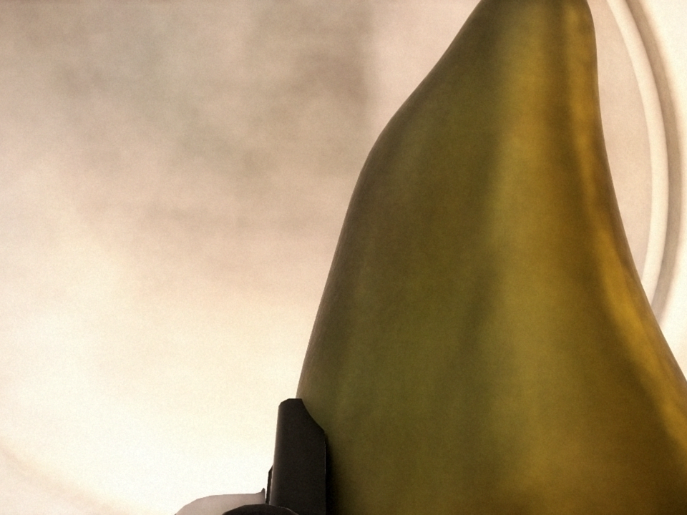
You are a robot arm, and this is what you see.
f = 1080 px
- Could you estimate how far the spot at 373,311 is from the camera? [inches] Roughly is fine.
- 6 inches
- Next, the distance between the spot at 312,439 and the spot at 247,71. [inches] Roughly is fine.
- 5 inches
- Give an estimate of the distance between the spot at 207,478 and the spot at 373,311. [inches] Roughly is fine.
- 5 inches
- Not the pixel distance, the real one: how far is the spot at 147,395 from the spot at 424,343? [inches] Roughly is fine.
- 5 inches
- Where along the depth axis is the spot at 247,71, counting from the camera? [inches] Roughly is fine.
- 9 inches
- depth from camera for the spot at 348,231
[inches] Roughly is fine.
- 6 inches
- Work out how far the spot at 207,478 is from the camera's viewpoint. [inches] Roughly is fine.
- 10 inches
